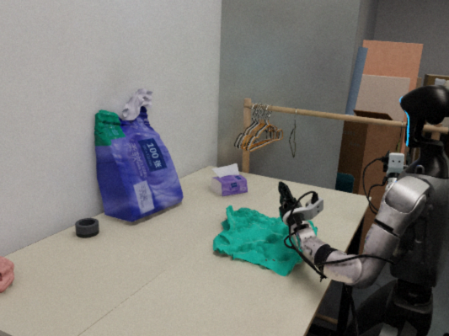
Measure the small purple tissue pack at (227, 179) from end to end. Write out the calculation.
Real span: about 13.3 cm
Endpoints: (211, 182), (244, 177)
Span in pixels = sqrt((244 - 211)^2 + (182 - 177)^2) = 33 px
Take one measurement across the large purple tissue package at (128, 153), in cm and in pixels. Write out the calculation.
Real span: about 34.8 cm
Endpoints: (117, 114), (147, 215)
Span in pixels = sqrt((147 - 117)^2 + (215 - 114)^2) = 105 px
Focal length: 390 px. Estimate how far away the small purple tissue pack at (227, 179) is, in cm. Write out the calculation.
Depth = focal length * real span / span in pixels = 390 * 13.3 / 33 = 157.2 cm
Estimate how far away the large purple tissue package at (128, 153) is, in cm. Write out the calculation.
Depth = focal length * real span / span in pixels = 390 * 34.8 / 105 = 129.3 cm
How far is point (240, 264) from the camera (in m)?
1.052
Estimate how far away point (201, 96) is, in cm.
176.4
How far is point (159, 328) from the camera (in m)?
0.793
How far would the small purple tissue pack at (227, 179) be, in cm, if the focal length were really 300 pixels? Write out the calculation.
Depth = focal length * real span / span in pixels = 300 * 13.3 / 33 = 120.9 cm
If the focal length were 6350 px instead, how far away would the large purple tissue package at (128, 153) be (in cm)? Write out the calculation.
Depth = focal length * real span / span in pixels = 6350 * 34.8 / 105 = 2104.6 cm
